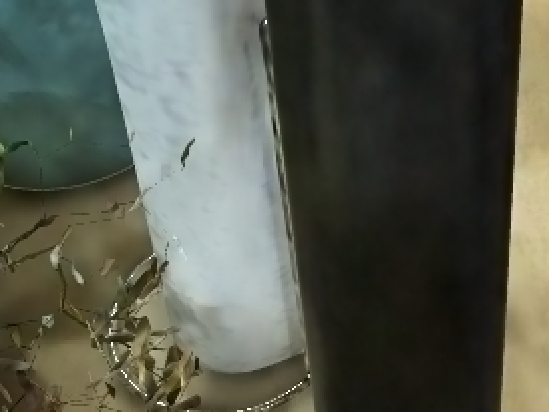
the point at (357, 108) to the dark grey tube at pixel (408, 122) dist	0.3 inches
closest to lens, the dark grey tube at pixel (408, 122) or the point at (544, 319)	the dark grey tube at pixel (408, 122)
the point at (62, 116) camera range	22.2 inches
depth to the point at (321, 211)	5.4 inches
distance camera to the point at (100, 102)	22.4 inches
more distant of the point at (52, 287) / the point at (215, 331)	the point at (52, 287)
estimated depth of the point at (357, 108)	4.8 inches
